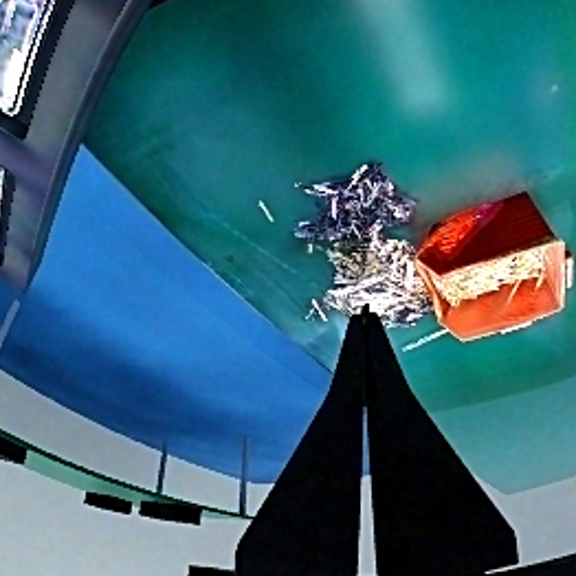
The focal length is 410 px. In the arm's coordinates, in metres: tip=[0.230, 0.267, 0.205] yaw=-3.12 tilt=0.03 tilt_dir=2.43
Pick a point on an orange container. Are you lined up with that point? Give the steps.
Orange container: at (500, 227)
Where the gripper would land: (346, 70)
Offset right in the picture ≈ 0.126 m
Offset up in the picture ≈ -0.119 m
Picture right, in the arm's axes = (cos(yaw), sin(yaw)) = (cos(-3.12), sin(-3.12)) = (-1.000, -0.022)
Picture up, in the arm's axes = (-sin(yaw), cos(yaw)) = (0.022, -1.000)
Move = offset right × picture right + offset up × picture up = 0.126 × (-1.000, -0.022) + (-0.119) × (0.022, -1.000) = (-0.129, 0.116) m
Target = tip + move = (0.230, 0.267) + (-0.129, 0.116) = (0.101, 0.383) m
Distance to move = √((-0.129)² + 0.116²) = 0.173 m
Lined up (within 0.02 m)? 0.173 ≥ 0.02, so no
